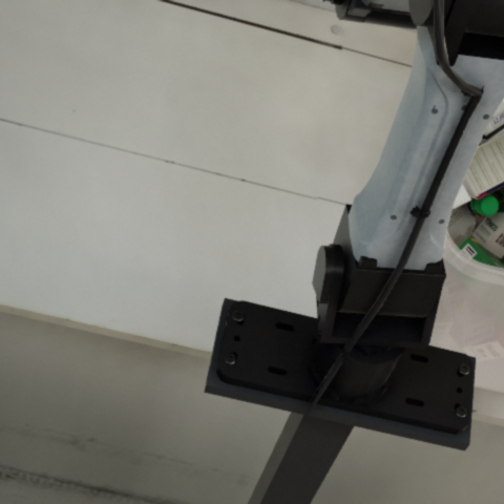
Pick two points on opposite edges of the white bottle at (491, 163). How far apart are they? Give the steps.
True span ≈ 4.5 cm
Edges: (482, 144), (503, 186)
Apparent span = √((503 - 482)² + (186 - 144)²) = 47 px
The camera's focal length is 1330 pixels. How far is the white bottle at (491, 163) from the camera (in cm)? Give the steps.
Distance = focal length × true span / apparent span = 1330 × 4.5 / 47 = 127.3 cm
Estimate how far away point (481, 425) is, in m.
1.37
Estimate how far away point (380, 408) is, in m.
1.02
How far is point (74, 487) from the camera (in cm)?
158.4
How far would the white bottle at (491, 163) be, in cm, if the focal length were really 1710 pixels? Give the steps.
Distance = focal length × true span / apparent span = 1710 × 4.5 / 47 = 163.7 cm
